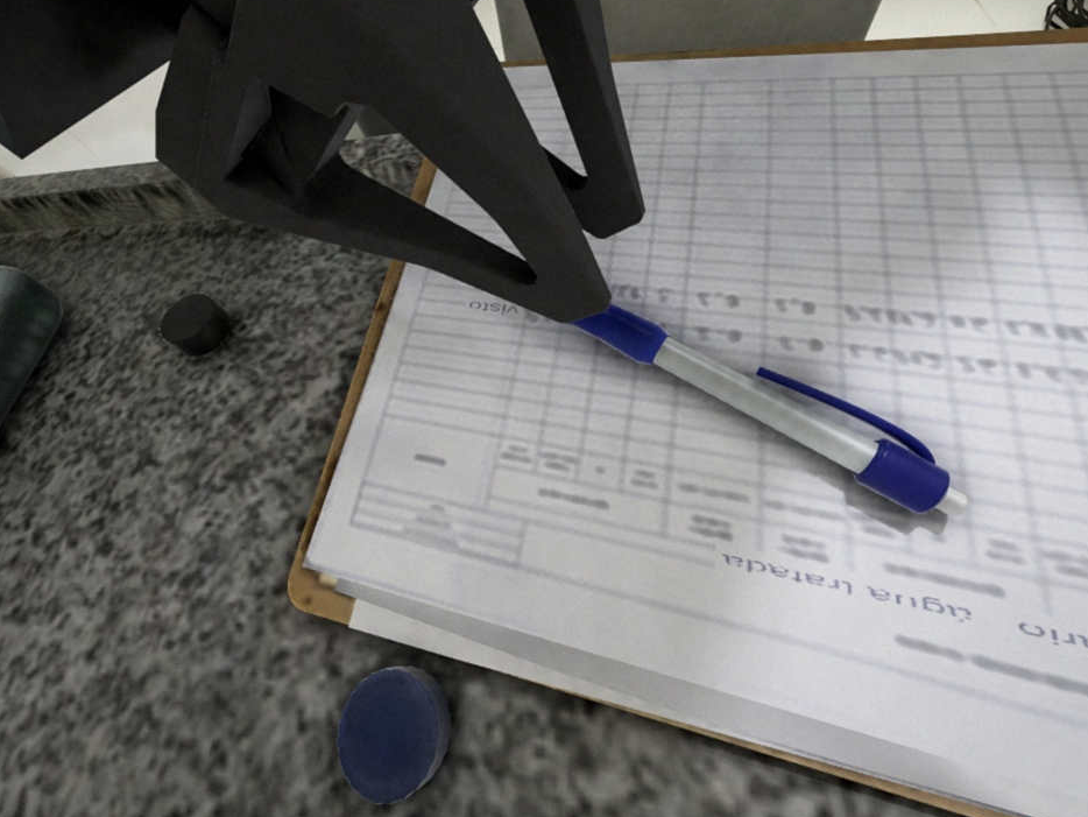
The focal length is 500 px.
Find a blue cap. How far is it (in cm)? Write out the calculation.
Pixel: (384, 738)
Endpoints: (338, 735), (449, 735)
Apparent span = 449 − 338 = 111 px
Physical span ≈ 2.7 cm
Depth = focal length × physical span / apparent span = 500 × 2.7 / 111 = 12.2 cm
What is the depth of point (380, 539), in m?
0.14
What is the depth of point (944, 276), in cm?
14.0
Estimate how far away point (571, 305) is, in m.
0.10
